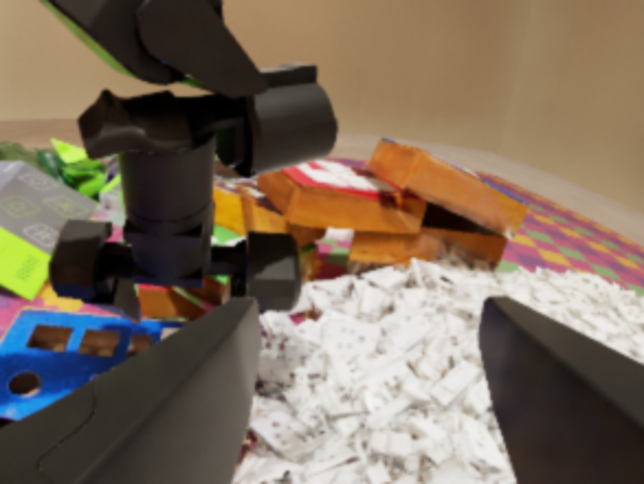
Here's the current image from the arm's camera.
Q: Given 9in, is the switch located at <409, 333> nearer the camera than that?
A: nope
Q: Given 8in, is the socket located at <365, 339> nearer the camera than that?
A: nope
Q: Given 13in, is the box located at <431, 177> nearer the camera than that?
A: nope
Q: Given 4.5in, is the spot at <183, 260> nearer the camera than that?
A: nope
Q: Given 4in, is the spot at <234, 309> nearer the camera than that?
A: yep
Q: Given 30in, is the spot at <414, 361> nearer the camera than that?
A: yep
